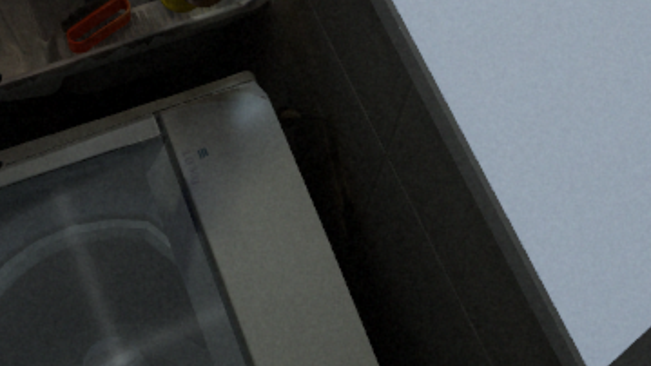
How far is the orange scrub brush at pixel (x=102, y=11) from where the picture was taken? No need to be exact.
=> approx. 1.7 m
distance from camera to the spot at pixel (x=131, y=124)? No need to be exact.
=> approx. 1.6 m
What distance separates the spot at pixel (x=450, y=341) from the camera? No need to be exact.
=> approx. 1.6 m
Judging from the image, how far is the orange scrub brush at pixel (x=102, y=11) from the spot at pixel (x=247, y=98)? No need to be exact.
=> approx. 0.3 m
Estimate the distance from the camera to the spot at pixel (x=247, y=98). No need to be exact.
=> approx. 1.6 m
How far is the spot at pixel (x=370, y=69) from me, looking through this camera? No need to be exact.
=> approx. 1.5 m
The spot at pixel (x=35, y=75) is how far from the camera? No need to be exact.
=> approx. 1.7 m
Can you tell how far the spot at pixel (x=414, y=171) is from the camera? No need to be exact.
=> approx. 1.5 m
